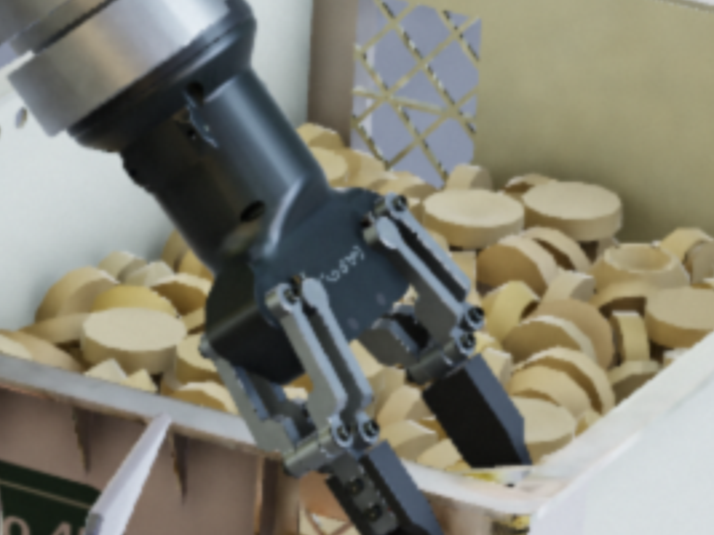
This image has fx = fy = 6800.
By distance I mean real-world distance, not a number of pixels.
The segment joining point (688,450) and point (661,250) has a length of 0.3 meters.
Point (423,437) is at a depth of 2.4 meters.
Measured from the camera, point (661,250) is 2.5 meters away.
The z-distance from the camera to point (193,60) is 2.1 meters.
Measured in 3D, the distance from point (30,100) to point (423,437) is 0.3 meters.
